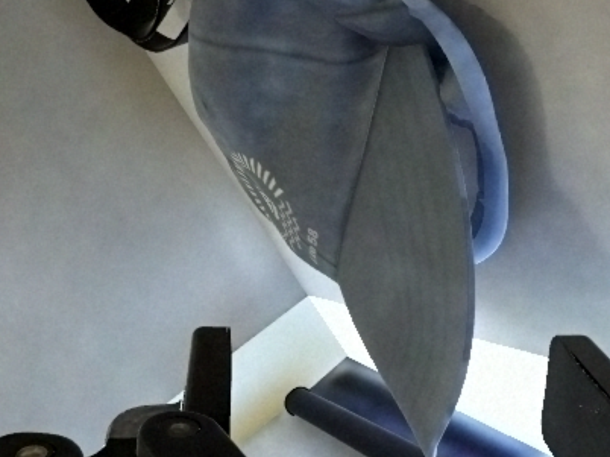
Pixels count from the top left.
to reach the point at <292, 108> the gripper should move how much each direction in its frame
[A] left: 1 cm, up: 3 cm, forward: 17 cm [B] left: 1 cm, down: 3 cm, forward: 17 cm

[A]

How far forward of the tool tip is the blue-grey cap located at <334, 158>, along the tool axis?
[A] 16 cm [B] 26 cm

[A]

What's the sideways correction so the jaws line up with the point at <386, 365>?
[A] left: 3 cm [B] right: 3 cm

[B]

How much up or down, in gripper terms, separates the jaws' aim from the blue-grey cap located at <334, 158>, in cm? A rough figure will do.

up: 1 cm

Tell me how far into the scene the point at <386, 365> sits, measured from the camera.
[A] 32 cm [B] 51 cm [C] 135 cm [D] 83 cm

[A]

